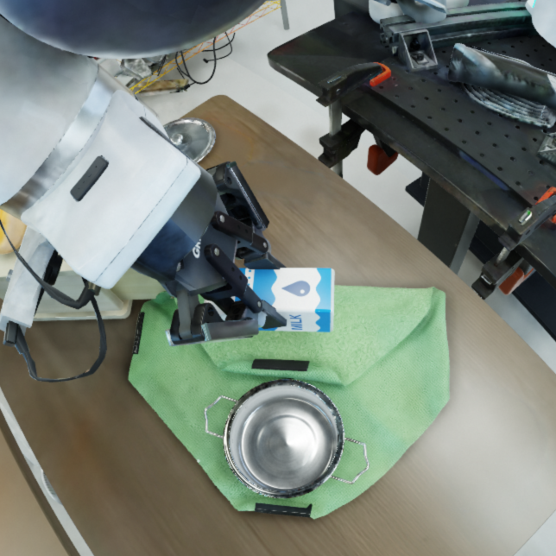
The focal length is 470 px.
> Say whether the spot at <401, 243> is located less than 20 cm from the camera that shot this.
No
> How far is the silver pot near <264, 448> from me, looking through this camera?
I'd estimate 38.3 cm.
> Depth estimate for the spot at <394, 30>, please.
Estimated at 53.2 cm.
